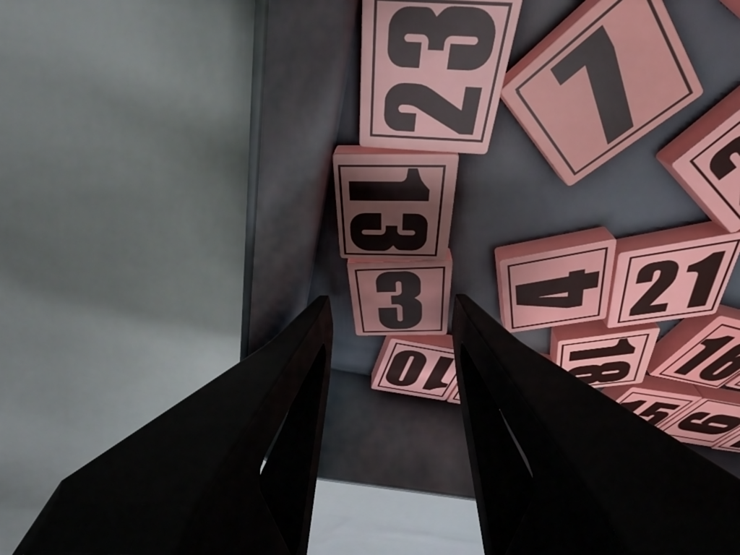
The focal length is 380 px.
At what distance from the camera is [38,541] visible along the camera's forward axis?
0.129ft

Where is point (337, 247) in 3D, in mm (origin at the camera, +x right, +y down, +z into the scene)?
(-10, -9, 113)

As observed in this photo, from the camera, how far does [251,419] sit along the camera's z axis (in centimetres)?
5.6

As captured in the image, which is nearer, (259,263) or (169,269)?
(259,263)

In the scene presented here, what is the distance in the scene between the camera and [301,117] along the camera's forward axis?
0.072m

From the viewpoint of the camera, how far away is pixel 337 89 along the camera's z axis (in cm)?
8.5

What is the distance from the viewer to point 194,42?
0.087 metres

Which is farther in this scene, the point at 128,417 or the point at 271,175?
the point at 128,417

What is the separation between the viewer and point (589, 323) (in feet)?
0.409

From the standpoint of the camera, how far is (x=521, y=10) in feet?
0.252

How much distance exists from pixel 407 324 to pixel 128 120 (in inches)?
3.79

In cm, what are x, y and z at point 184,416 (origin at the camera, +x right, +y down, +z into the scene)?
(-2.8, 2.1, 5.7)

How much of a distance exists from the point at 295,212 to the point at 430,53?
4.4 centimetres

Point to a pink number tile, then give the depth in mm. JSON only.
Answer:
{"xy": [404, 297], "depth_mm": 115}

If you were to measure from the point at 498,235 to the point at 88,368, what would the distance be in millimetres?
171

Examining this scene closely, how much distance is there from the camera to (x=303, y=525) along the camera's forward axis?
0.284 ft

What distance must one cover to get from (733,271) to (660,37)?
79mm

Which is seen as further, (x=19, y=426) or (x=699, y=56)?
(x=19, y=426)
